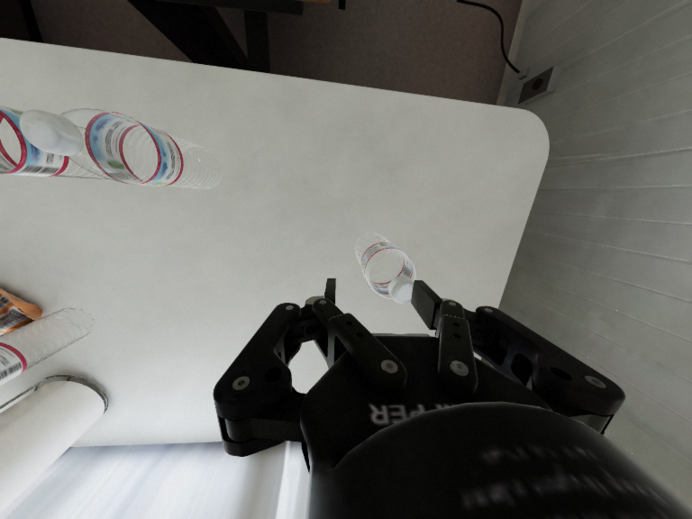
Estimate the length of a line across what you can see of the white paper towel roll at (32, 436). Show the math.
Real span ≈ 12.6 cm
Edges: (6, 409), (55, 460)
Apparent span = √((55 - 6)² + (460 - 409)²) = 71 px
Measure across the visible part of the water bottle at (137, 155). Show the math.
Real span ≈ 6.3 cm
Edges: (130, 183), (146, 123)
Apparent span = √((146 - 130)² + (183 - 123)²) = 62 px
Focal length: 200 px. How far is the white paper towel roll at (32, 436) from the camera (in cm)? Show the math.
Distance = focal length · real span / apparent span = 200 · 12.6 / 71 = 35.5 cm
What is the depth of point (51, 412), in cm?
37.0
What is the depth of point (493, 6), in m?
0.881
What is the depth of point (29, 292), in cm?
36.8
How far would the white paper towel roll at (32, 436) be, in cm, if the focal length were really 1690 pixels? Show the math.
Distance = focal length · real span / apparent span = 1690 · 12.6 / 71 = 299.9 cm
